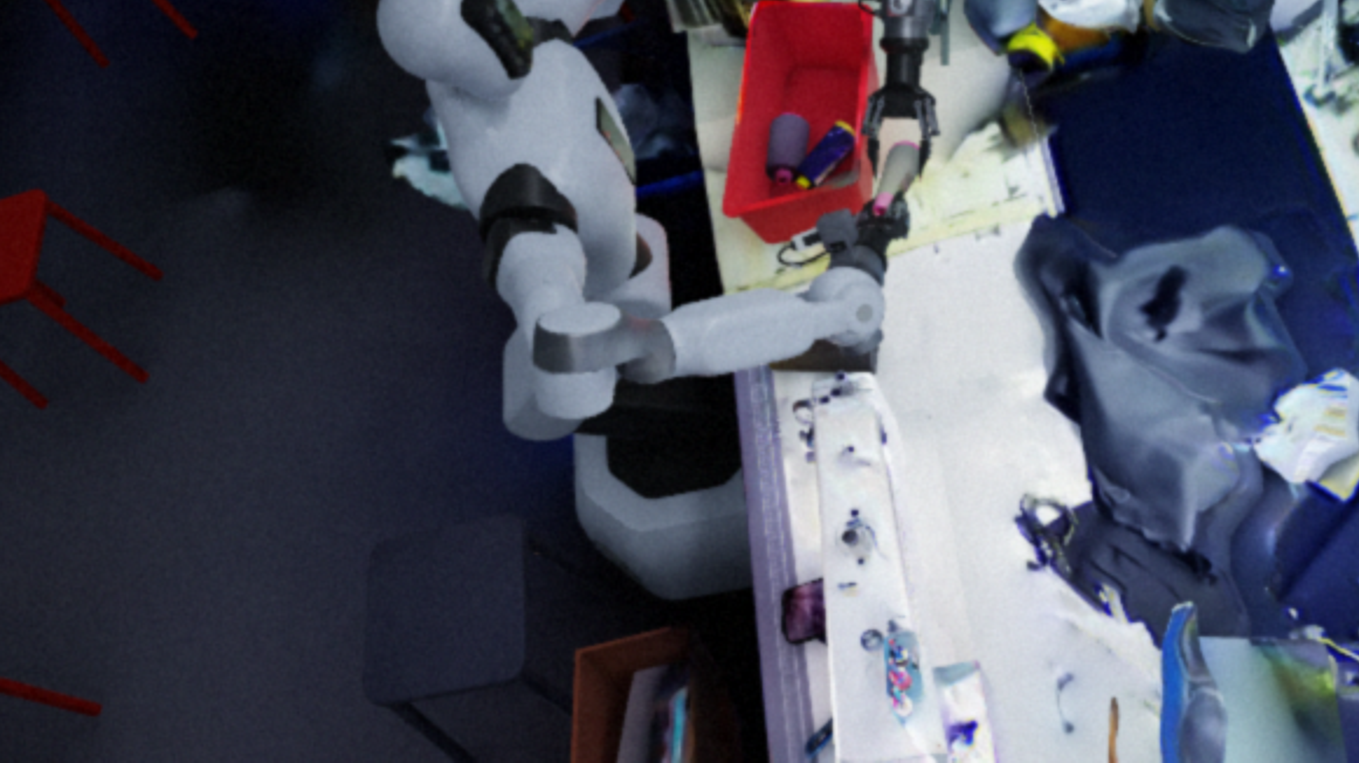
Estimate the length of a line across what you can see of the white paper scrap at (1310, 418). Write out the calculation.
True size ≈ 10.9 cm
Opposite edges: (1290, 391), (1340, 460)
Size in the image = √((1340 − 1290)² + (460 − 391)²) = 85 px
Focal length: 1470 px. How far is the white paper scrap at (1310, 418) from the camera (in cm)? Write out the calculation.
Depth = focal length × true size ÷ size in the image = 1470 × 10.9 ÷ 85 = 188.5 cm
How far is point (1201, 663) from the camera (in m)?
1.578
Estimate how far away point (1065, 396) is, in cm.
206.0
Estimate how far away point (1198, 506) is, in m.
1.897
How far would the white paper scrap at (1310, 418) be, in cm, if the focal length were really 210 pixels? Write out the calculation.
Depth = focal length × true size ÷ size in the image = 210 × 10.9 ÷ 85 = 26.9 cm
